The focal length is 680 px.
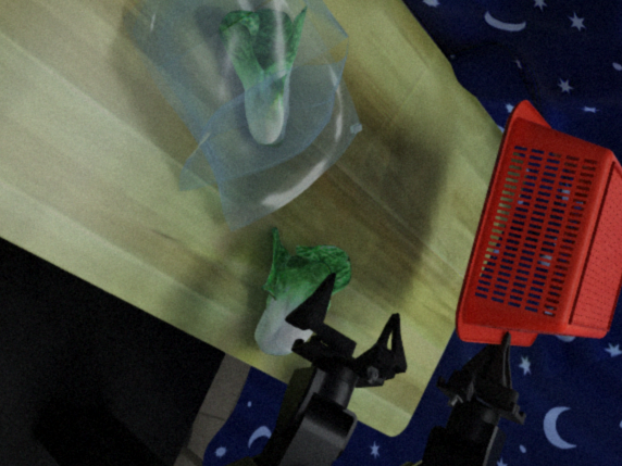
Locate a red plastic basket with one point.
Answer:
(605, 212)

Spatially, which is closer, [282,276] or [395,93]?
[282,276]

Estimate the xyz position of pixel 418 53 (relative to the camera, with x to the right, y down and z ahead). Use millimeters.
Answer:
(172, -289, 1111)

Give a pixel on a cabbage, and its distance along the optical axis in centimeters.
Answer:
(271,124), 87.1 centimeters

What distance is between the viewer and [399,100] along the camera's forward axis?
43.52 inches

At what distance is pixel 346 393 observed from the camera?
0.773 metres

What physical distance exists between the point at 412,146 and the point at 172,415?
848 mm

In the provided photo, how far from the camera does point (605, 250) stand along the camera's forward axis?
0.807 meters

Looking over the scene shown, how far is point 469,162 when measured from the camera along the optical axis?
126.2cm

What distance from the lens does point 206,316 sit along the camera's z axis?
936mm

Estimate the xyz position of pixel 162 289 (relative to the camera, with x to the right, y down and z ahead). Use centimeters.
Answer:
(-19.4, 7.4, 88.0)

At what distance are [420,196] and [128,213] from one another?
551 mm

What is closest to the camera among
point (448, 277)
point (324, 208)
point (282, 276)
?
point (282, 276)

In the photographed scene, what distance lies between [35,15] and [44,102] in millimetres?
91

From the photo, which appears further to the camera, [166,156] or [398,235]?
[398,235]

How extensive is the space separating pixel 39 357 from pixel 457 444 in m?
0.845

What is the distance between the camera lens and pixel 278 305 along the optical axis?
0.948 meters

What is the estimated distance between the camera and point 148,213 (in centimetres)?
84.3

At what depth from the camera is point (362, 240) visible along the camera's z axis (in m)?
1.116

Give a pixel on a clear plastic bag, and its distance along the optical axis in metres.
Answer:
(260, 65), 0.792 metres
